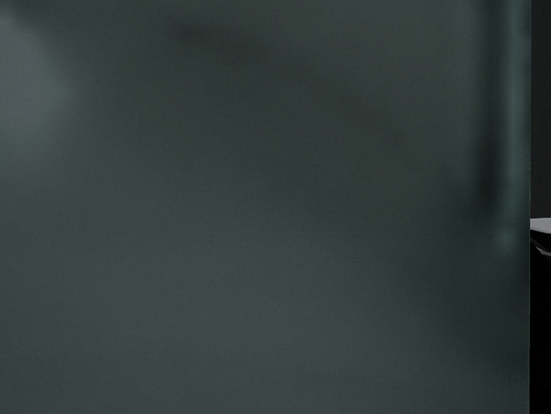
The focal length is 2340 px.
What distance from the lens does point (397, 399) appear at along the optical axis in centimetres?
44.7

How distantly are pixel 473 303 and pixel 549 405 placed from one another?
2.06 inches

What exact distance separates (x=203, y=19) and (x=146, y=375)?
6.5cm

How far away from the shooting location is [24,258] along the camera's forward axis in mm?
414

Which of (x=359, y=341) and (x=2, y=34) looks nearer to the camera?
(x=2, y=34)

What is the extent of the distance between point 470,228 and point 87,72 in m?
0.084

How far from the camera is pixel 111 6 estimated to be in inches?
16.39

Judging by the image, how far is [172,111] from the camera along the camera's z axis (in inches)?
16.64

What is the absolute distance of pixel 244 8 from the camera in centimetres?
42.7

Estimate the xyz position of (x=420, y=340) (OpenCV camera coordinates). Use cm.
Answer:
(2.8, 2.5, 44.8)

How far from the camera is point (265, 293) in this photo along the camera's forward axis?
17.06 inches

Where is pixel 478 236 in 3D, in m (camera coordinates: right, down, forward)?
(0.039, 0.006, 0.451)

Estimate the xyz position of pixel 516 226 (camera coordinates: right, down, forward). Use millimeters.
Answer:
(47, 4, 454)

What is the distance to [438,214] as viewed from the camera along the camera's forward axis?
1.466 feet

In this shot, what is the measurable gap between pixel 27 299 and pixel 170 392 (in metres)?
0.033

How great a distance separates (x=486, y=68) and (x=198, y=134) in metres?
0.061

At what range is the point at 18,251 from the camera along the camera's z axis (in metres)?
0.413

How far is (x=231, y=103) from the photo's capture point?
0.427m

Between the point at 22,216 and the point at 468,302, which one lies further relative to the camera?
the point at 468,302

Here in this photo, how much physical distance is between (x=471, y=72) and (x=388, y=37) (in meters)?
0.019

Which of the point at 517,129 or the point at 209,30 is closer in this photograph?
the point at 209,30
